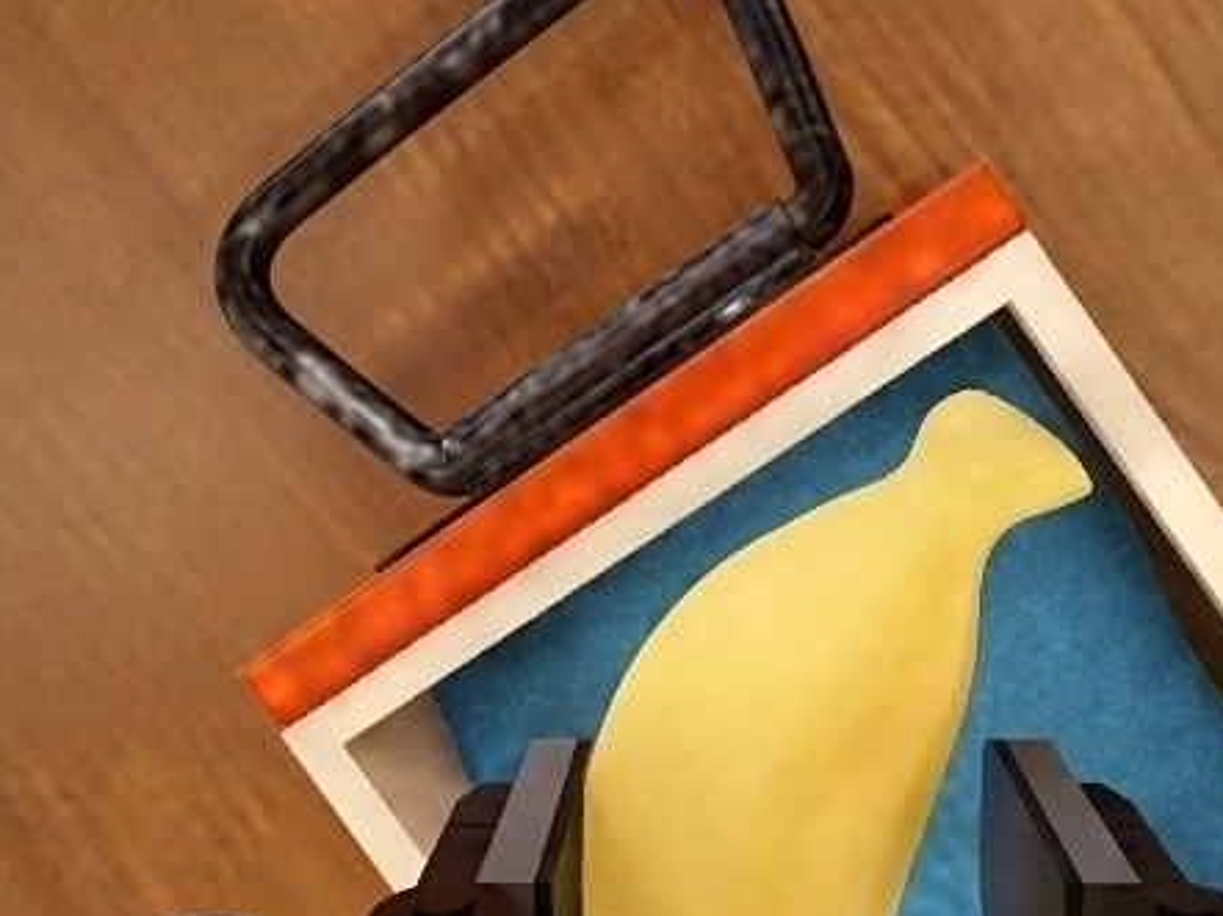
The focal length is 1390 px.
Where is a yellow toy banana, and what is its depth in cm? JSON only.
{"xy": [823, 712], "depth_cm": 13.0}
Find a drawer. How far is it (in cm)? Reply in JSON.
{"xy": [535, 510], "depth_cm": 16.8}
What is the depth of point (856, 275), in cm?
15.9
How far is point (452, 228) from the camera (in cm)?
25.3
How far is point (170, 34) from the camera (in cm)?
25.5
